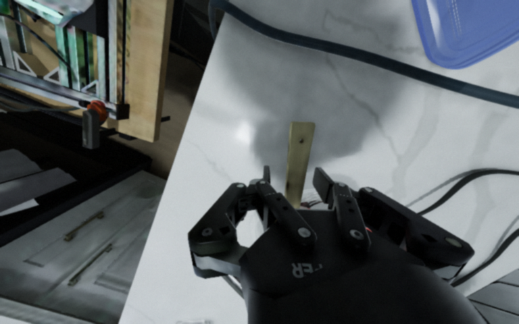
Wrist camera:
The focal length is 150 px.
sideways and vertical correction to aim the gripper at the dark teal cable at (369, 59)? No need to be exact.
6 centimetres to the right / 11 centimetres up.

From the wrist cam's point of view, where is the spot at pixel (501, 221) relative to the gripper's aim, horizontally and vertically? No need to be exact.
36 centimetres to the right / 11 centimetres down.

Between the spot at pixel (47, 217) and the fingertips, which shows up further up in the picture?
The fingertips.

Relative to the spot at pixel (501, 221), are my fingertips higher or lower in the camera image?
Higher.

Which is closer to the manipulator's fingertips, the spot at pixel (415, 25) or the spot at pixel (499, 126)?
The spot at pixel (415, 25).

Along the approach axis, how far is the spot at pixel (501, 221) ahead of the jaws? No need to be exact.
4 centimetres.

